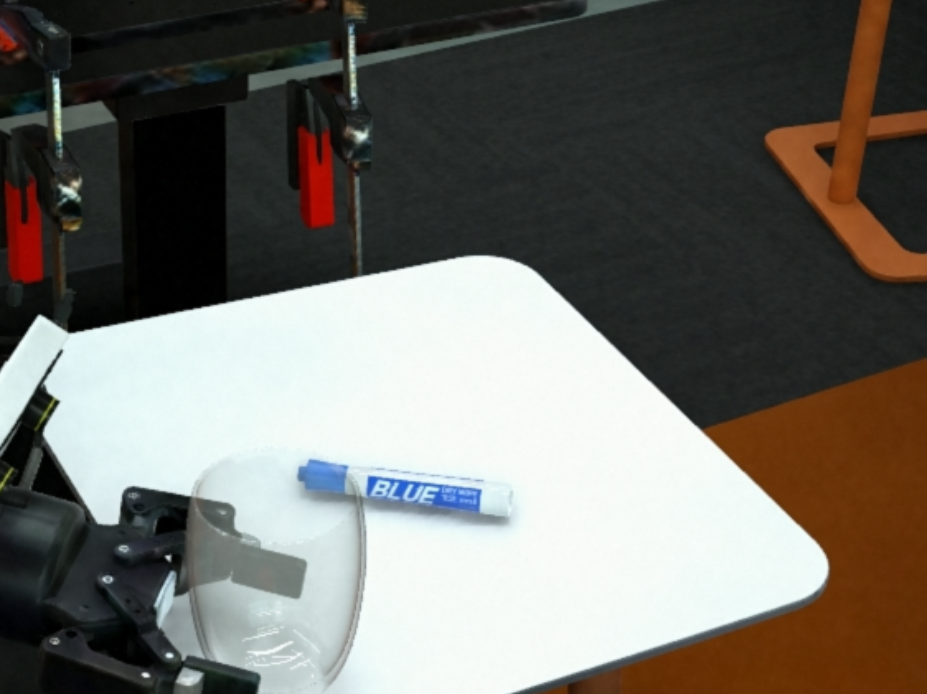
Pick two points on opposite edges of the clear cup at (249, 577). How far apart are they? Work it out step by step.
True size ≈ 8.5 cm
Opposite edges: (186, 577), (364, 577)
Size in the image = 364 - 186 = 178 px
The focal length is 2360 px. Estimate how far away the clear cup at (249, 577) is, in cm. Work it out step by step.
Distance from the camera = focal length · true size / size in the image = 2360 · 8.5 / 178 = 112.7 cm
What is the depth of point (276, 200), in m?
2.953
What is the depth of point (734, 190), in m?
2.992
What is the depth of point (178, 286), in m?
1.718
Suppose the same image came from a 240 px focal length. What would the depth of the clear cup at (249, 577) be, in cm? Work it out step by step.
Distance from the camera = focal length · true size / size in the image = 240 · 8.5 / 178 = 11.5 cm
